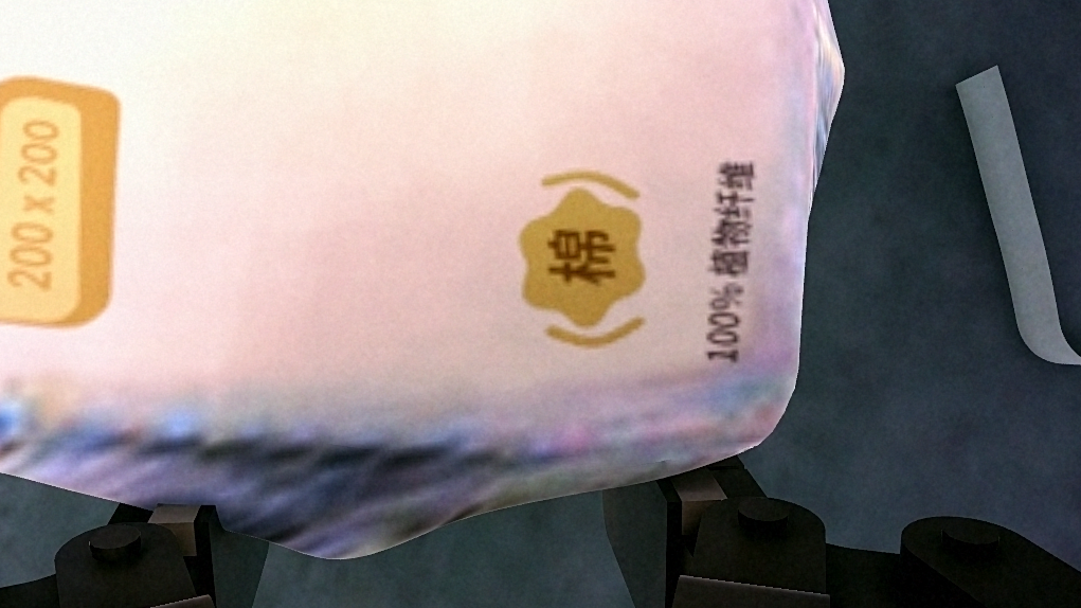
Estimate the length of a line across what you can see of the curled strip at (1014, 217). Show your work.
Real size: about 6.4 cm
Endpoints: (966, 79), (1066, 364)
Size in the image = sqrt((1066 - 966)^2 + (364 - 79)^2) = 302 px
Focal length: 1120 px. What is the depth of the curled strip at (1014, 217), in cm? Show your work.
Distance = focal length * real size / size in the image = 1120 * 6.4 / 302 = 23.7 cm
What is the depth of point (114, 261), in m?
0.12
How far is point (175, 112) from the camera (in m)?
0.12
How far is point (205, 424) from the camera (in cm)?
12.0
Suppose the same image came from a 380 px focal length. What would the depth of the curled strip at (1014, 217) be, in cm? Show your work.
Distance = focal length * real size / size in the image = 380 * 6.4 / 302 = 8.1 cm
